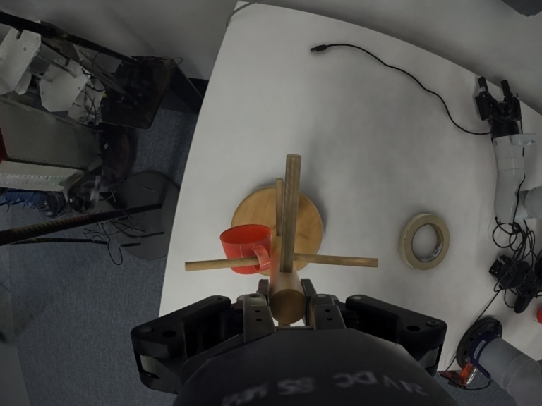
Looking at this photo, is point [471, 100] or the wooden mug tree located at [287, 208] farther from where the picture was taken?
point [471, 100]

Depth estimate for the masking tape located at [425, 262], please. Report lengths in centimeters.
50.0 centimetres

Depth to point [75, 278], please. Report lengths in centimeters.
129.0 centimetres

How far does the black cable located at [322, 48] lie from the point of view of this shot? Report lengths in centimeters.
50.6 centimetres

Camera distance of point [90, 326]? Report lengths in centimeters.
129.7 centimetres

For this image, determine the depth of point [1, 125]. Report lengths in centimeters.
51.9 centimetres

Compared to point [389, 131], how much farther from the lens is point [58, 320]? Report lengths in centimeters.
78.2 centimetres

